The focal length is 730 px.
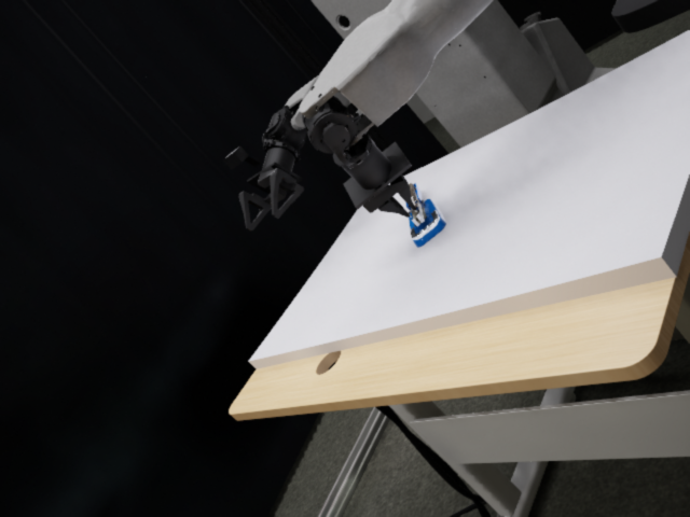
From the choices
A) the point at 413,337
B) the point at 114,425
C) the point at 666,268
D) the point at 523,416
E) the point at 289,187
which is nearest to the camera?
the point at 666,268

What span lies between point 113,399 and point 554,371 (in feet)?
5.113

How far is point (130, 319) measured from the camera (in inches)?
83.18

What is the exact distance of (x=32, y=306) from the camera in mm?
1936

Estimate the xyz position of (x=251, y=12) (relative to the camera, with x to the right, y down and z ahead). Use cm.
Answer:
(-36.1, -95.4, 281.1)

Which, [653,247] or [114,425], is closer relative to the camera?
[653,247]

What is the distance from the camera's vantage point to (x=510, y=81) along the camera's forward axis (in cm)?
137.7

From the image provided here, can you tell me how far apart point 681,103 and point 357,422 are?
159.9 cm

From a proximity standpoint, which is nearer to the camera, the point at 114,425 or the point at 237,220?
the point at 114,425

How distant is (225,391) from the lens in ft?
7.335

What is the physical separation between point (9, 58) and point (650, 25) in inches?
69.17

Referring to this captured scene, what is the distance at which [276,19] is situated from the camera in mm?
2312

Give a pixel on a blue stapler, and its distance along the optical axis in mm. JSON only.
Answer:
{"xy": [433, 224], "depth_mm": 1125}

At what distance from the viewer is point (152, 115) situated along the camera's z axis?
2387 millimetres

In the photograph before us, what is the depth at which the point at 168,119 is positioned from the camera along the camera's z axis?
2418mm

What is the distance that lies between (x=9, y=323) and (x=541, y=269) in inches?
59.59

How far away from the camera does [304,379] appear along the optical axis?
1113 mm

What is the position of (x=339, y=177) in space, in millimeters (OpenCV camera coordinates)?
(-23, -319, 2849)
